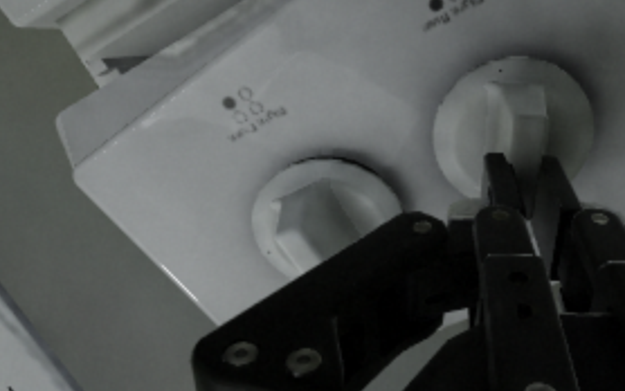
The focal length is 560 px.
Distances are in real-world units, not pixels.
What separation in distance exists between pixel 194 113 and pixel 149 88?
0.061 ft

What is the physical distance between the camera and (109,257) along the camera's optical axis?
39.7 cm

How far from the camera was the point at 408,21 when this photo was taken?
16.9 cm

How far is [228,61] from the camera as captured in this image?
0.19 metres

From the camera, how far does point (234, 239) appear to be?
22.2cm

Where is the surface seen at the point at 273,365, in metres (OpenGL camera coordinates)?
(-0.004, -0.025, -0.089)

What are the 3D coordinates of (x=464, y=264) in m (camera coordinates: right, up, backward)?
(0.034, -0.015, -0.119)

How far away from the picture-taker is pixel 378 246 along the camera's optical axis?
0.12m

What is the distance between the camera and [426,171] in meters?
0.19

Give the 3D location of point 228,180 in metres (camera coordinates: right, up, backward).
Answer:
(-0.026, 0.005, -0.210)

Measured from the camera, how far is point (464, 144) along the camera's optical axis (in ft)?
0.57

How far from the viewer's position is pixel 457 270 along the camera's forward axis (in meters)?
0.12

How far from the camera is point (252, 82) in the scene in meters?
0.19

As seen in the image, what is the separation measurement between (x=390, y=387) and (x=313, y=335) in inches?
11.46
